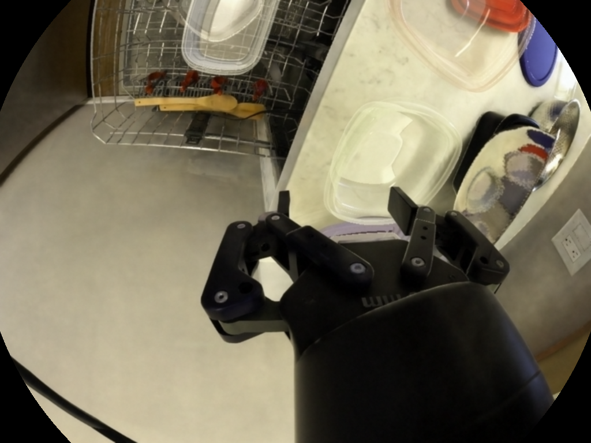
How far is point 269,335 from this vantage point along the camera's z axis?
33.7 cm

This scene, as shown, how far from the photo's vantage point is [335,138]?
0.804 feet

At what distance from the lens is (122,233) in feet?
1.158

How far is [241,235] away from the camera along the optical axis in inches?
4.14

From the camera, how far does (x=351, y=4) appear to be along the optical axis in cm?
14.2

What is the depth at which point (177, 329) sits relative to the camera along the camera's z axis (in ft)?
0.945

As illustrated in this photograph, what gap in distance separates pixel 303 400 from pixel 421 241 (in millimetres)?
78

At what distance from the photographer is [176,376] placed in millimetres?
236

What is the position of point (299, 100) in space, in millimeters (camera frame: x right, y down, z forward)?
(17, -558, 892)

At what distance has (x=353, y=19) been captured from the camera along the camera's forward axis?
14.2 cm

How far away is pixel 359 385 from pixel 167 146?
0.509 m

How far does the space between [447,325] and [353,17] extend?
25.0 centimetres

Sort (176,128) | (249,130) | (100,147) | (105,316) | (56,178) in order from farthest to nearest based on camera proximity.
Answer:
(249,130) → (176,128) → (100,147) → (56,178) → (105,316)

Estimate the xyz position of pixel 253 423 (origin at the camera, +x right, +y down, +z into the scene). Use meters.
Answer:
(-0.064, 0.305, 0.223)

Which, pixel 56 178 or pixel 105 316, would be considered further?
pixel 56 178

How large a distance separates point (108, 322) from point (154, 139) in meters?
0.595

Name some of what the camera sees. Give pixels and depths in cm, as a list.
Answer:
- wooden utensil (219, 102): 49.5 cm
- clear container (359, 190): 30.7 cm
- dishwasher rack (317, 52): 41.4 cm
- wooden spatula (249, 108): 52.9 cm
- clear lunch box (244, 22): 29.4 cm
- large silver mixing bowl (502, 197): 16.4 cm
